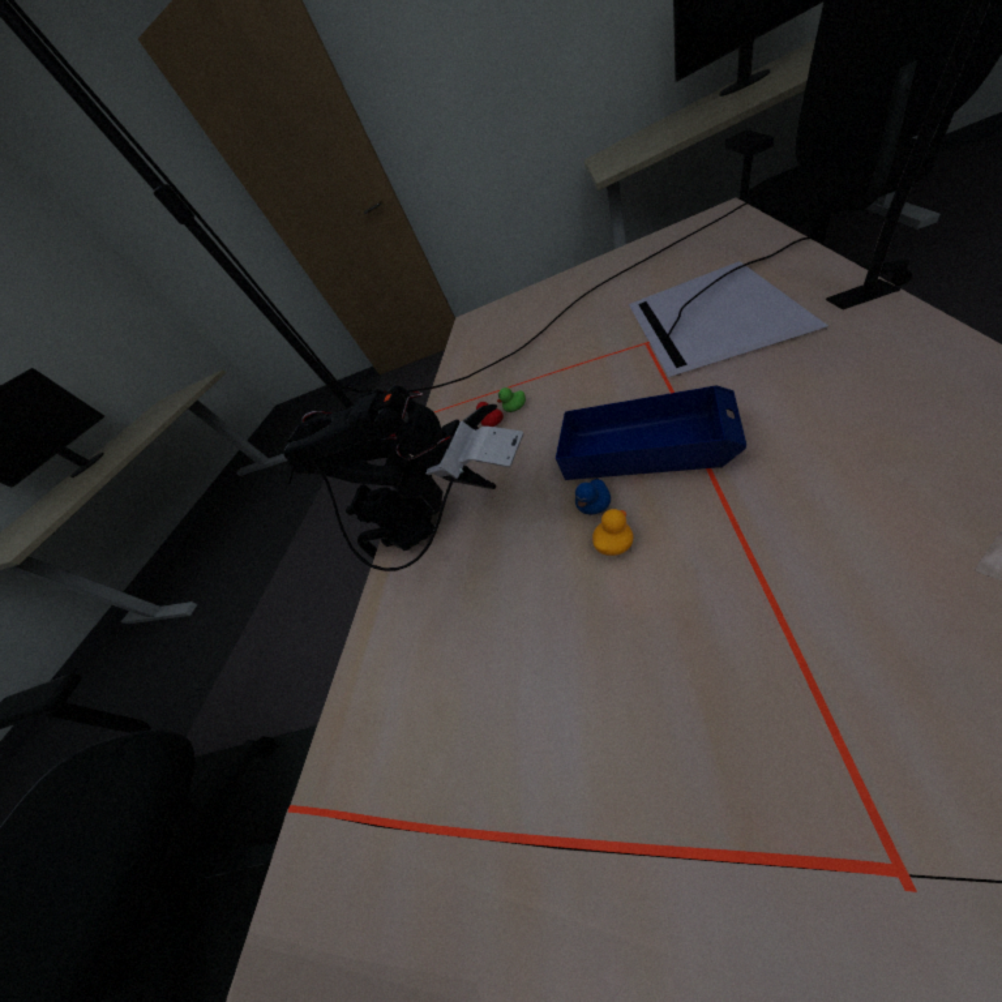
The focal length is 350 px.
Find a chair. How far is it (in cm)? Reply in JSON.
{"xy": [61, 838], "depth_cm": 78.8}
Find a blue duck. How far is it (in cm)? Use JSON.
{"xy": [586, 499], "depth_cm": 42.4}
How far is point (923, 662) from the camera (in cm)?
25.5
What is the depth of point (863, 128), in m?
1.069
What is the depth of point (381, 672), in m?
0.424
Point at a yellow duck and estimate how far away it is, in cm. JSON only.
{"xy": [608, 542], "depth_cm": 39.1}
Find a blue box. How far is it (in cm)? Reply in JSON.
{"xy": [606, 444], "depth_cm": 51.3}
